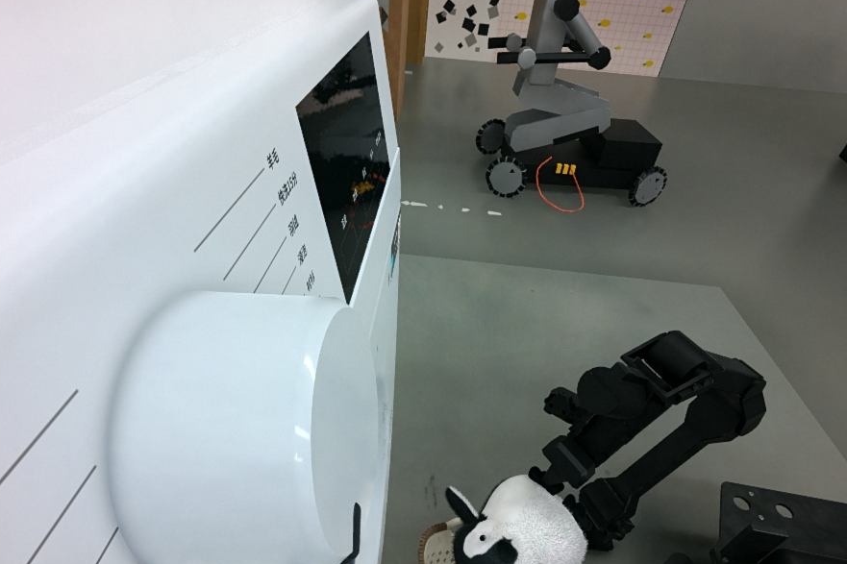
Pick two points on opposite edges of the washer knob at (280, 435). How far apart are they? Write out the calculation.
True size ≈ 5.0 cm
Endpoints: (107, 435), (377, 435)
Size in the image = 377 − 107 = 270 px
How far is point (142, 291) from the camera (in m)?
0.076
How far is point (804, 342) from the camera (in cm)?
143.3
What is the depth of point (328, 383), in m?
0.076
